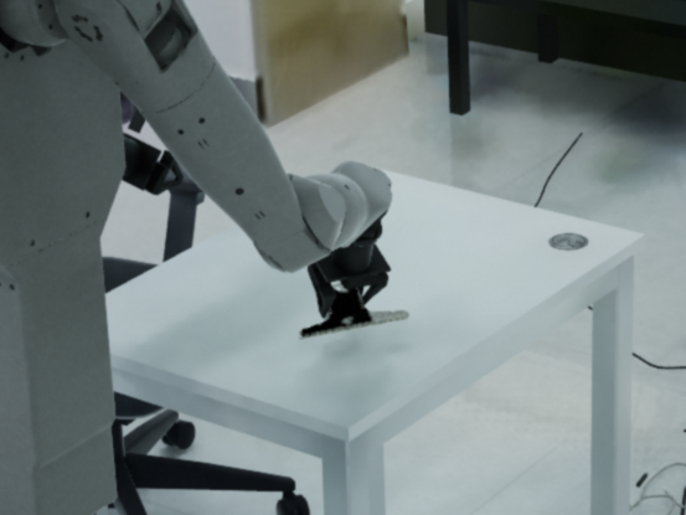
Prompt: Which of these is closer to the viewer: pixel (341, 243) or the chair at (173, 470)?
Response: pixel (341, 243)

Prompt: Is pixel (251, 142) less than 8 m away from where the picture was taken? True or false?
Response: True

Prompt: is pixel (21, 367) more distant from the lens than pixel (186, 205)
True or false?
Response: False

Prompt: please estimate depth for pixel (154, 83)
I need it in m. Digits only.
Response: 3.3

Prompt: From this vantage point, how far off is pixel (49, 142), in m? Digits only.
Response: 3.5

